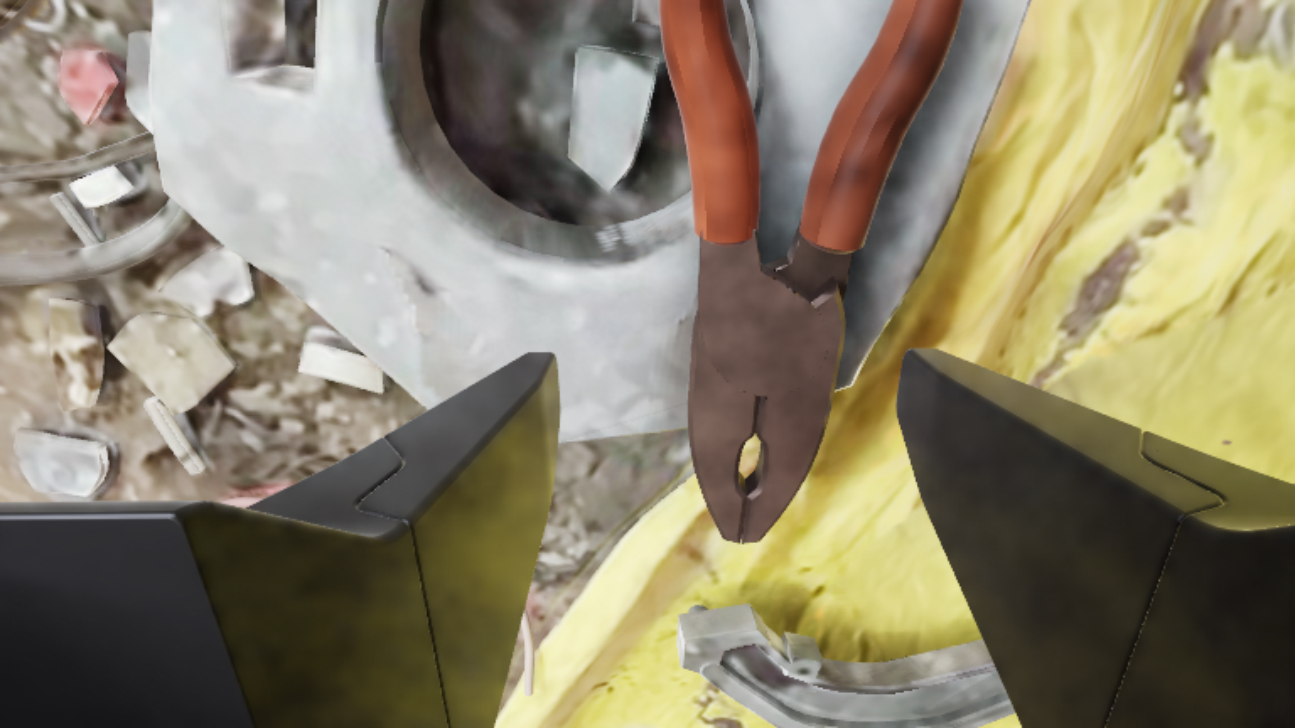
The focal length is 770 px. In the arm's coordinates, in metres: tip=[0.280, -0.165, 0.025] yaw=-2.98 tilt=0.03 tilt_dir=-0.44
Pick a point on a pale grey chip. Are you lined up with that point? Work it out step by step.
Pale grey chip: at (614, 120)
Going straight down, the gripper lands at: (713, 282)
Gap right in the image ≈ -0.021 m
Gap up in the image ≈ 0.025 m
Image right, in the arm's axes = (cos(yaw), sin(yaw)) = (cos(-2.98), sin(-2.98)) = (-0.987, -0.161)
Image up, in the arm's axes = (-sin(yaw), cos(yaw)) = (0.161, -0.987)
Move = gap right × image right + gap up × image up = -0.021 × (-0.987, -0.161) + 0.025 × (0.161, -0.987) = (0.025, -0.021) m
New position = tip + move = (0.280, -0.165) + (0.025, -0.021) = (0.305, -0.186) m
Distance to move = √(0.025² + (-0.021)²) = 0.033 m
Lined up (within 0.02 m)? 0.033 ≥ 0.02, so no
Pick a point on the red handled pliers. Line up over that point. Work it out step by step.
Red handled pliers: at (741, 315)
Going straight down, the gripper lands at: (713, 282)
Gap right in the image ≈ 0.006 m
Gap up in the image ≈ -0.007 m
Image right, in the arm's axes = (cos(yaw), sin(yaw)) = (cos(-2.98), sin(-2.98)) = (-0.987, -0.161)
Image up, in the arm's axes = (-sin(yaw), cos(yaw)) = (0.161, -0.987)
Move = gap right × image right + gap up × image up = 0.006 × (-0.987, -0.161) + (-0.007) × (0.161, -0.987) = (-0.007, 0.006) m
New position = tip + move = (0.280, -0.165) + (-0.007, 0.006) = (0.273, -0.159) m
Distance to move = √((-0.007)² + 0.006²) = 0.009 m
Lined up to begin with (within 0.02 m)? 0.009 < 0.02, so yes
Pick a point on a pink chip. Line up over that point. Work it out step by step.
Pink chip: at (80, 93)
Going straight down, the gripper lands at: (713, 282)
Gap right in the image ≈ -0.158 m
Gap up in the image ≈ 0.031 m
Image right, in the arm's axes = (cos(yaw), sin(yaw)) = (cos(-2.98), sin(-2.98)) = (-0.987, -0.161)
Image up, in the arm's axes = (-sin(yaw), cos(yaw)) = (0.161, -0.987)
Move = gap right × image right + gap up × image up = -0.158 × (-0.987, -0.161) + 0.031 × (0.161, -0.987) = (0.161, -0.005) m
New position = tip + move = (0.280, -0.165) + (0.161, -0.005) = (0.441, -0.170) m
Distance to move = √(0.161² + (-0.005)²) = 0.161 m
Lined up to begin with (within 0.02 m)? 0.161 ≥ 0.02, so no
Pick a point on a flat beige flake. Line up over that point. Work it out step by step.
Flat beige flake: at (150, 354)
Going straight down, the gripper lands at: (713, 282)
Gap right in the image ≈ -0.163 m
Gap up in the image ≈ -0.044 m
Image right, in the arm's axes = (cos(yaw), sin(yaw)) = (cos(-2.98), sin(-2.98)) = (-0.987, -0.161)
Image up, in the arm's axes = (-sin(yaw), cos(yaw)) = (0.161, -0.987)
Move = gap right × image right + gap up × image up = -0.163 × (-0.987, -0.161) + (-0.044) × (0.161, -0.987) = (0.154, 0.070) m
New position = tip + move = (0.280, -0.165) + (0.154, 0.070) = (0.434, -0.095) m
Distance to move = √(0.154² + 0.070²) = 0.169 m
Lined up to begin with (within 0.02 m)? 0.169 ≥ 0.02, so no
